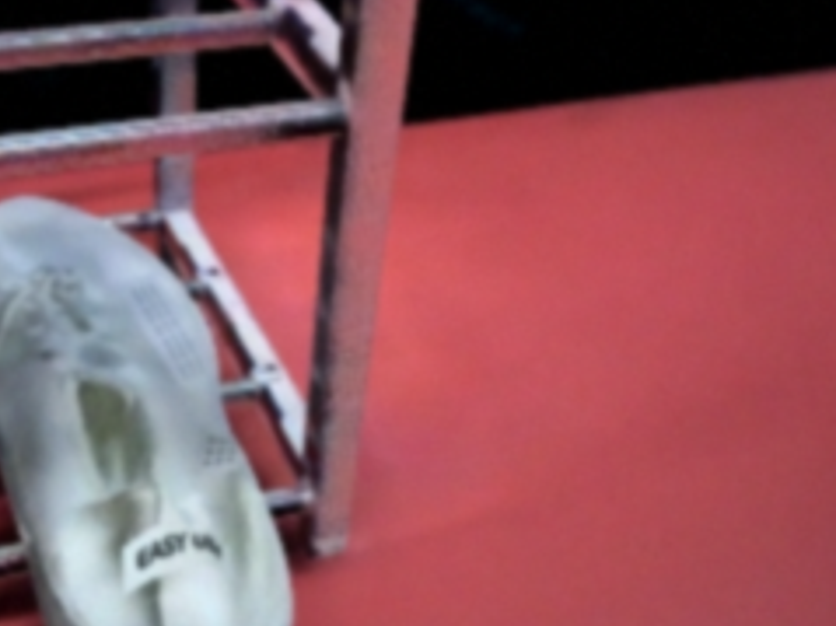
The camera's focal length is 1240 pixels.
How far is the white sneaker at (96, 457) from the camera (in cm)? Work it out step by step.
True span ≈ 8.4 cm
Opposite edges: (6, 486), (226, 416)
Span in pixels = √((226 - 6)² + (486 - 416)²) = 231 px
Depth = focal length · true span / span in pixels = 1240 · 8.4 / 231 = 45.1 cm
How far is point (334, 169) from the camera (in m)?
0.388
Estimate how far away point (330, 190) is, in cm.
39.4
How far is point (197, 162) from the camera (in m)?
0.730
